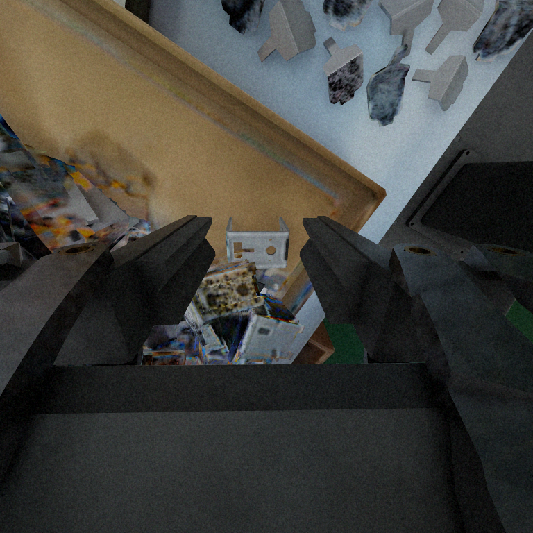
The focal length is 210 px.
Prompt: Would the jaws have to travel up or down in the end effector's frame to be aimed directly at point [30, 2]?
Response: up

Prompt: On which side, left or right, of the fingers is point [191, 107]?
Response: left

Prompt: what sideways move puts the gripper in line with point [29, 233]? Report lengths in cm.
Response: 12.5 left

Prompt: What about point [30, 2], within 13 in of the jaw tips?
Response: Yes.

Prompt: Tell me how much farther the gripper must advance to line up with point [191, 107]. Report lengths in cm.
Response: 2.5

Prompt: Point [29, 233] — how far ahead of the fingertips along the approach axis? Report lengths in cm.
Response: 0.6

